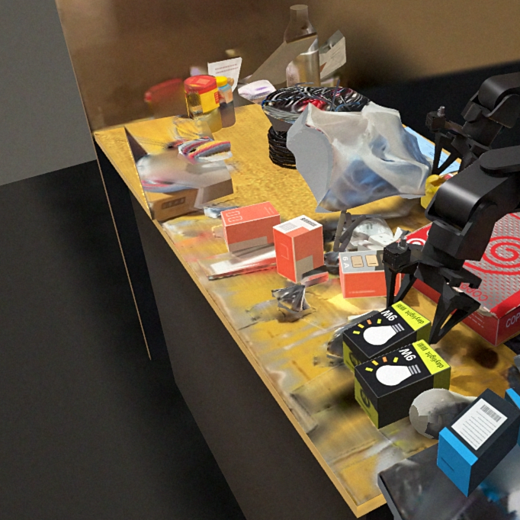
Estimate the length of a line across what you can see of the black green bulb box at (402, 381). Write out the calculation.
True size: about 12.2 cm
Endpoints: (357, 401), (446, 362)
Size in pixels = sqrt((446 - 357)^2 + (401 - 362)^2) = 97 px
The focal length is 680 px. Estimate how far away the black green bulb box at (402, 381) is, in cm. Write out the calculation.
Distance = focal length * true size / size in pixels = 680 * 12.2 / 97 = 85.5 cm
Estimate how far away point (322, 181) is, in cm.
118.4
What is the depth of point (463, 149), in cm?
116.7
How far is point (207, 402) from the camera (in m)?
1.534
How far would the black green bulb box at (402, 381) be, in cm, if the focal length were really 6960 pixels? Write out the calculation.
Distance = focal length * true size / size in pixels = 6960 * 12.2 / 97 = 875.4 cm
